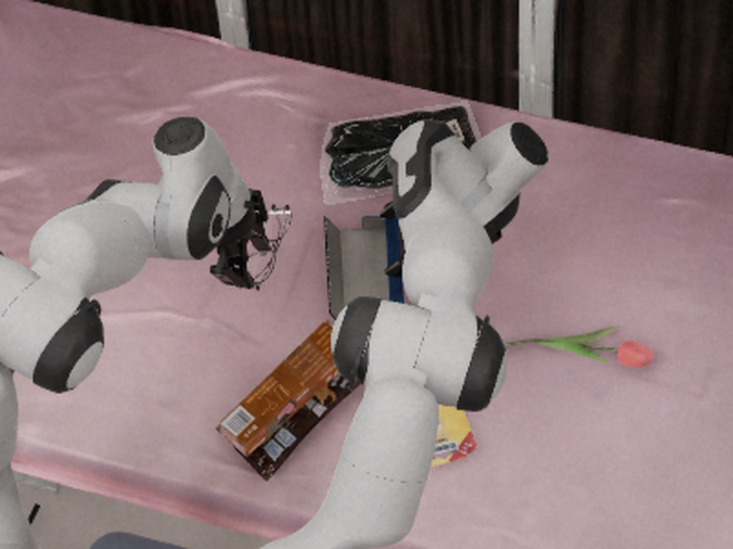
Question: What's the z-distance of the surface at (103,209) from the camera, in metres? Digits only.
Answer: 3.8

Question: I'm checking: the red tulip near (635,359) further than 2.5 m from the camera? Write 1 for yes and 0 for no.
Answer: 1

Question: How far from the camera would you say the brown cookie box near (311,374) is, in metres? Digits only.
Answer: 4.3

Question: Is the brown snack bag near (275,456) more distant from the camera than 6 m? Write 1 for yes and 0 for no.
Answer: 0

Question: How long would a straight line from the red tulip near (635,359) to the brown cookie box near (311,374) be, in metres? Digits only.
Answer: 0.5

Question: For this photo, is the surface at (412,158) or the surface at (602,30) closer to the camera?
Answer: surface at (412,158)

